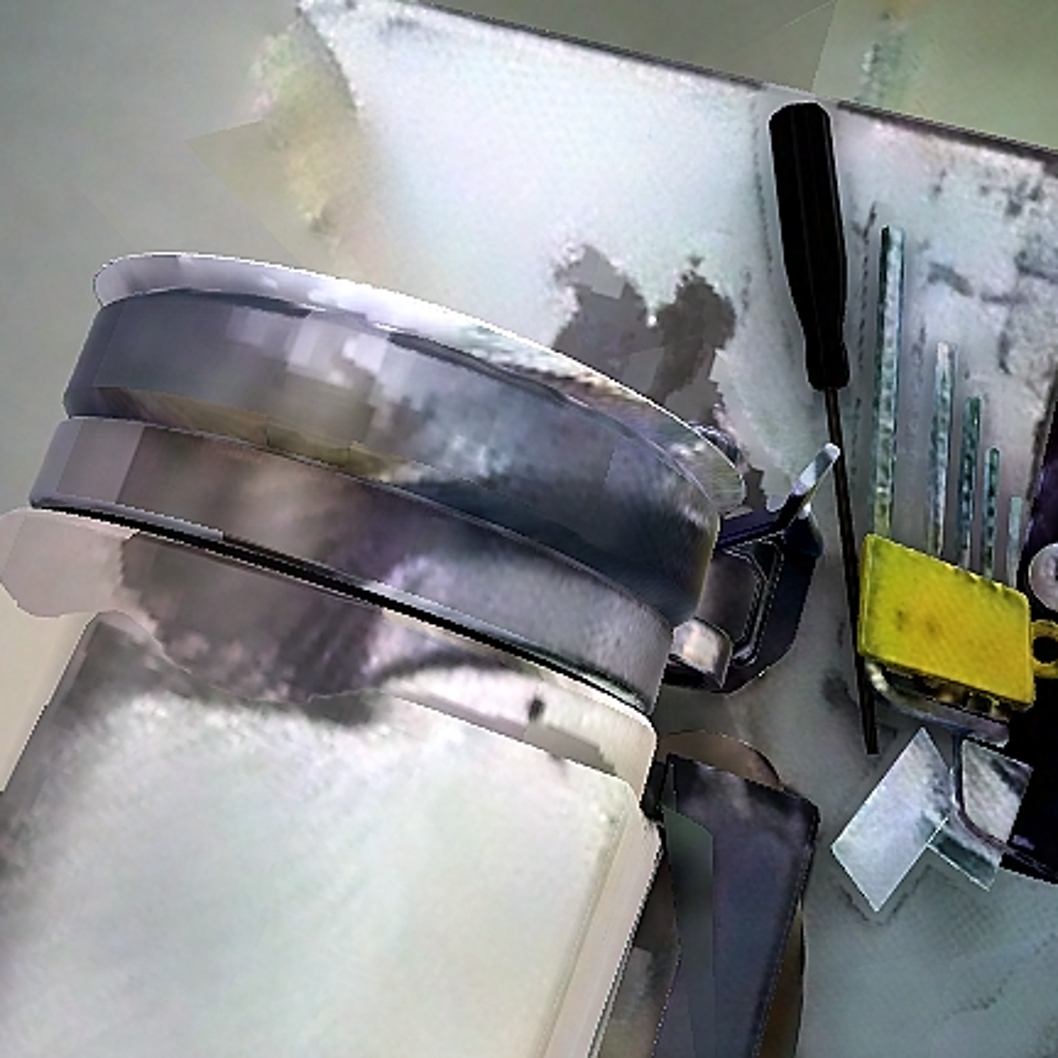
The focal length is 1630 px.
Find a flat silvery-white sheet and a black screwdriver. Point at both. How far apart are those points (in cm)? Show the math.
Flat silvery-white sheet: pixel (924, 814), depth ≈ 47.5 cm
Black screwdriver: pixel (792, 157), depth ≈ 52.8 cm
Gap across the image ≈ 19.9 cm
Depth gap = 52.8 - 47.5 = 5.3 cm
Total distance = √(gap across the image² + depth gap²) = √(19.9² + 5.3²) = 20.6 cm
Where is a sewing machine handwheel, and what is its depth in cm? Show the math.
Pixel: (623, 515)
Edges: (101, 308), (719, 524)
Size in pixels = √((719 - 101)² + (524 - 308)²) = 655 px
Physical size ≈ 11.6 cm
Distance from the camera = focal length · physical size / size in pixels = 1630 · 11.6 / 655 = 28.9 cm
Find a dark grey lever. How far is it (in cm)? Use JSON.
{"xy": [757, 890], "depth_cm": 41.2}
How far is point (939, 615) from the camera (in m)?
0.479
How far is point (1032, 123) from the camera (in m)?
1.376
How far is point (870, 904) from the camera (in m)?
0.470
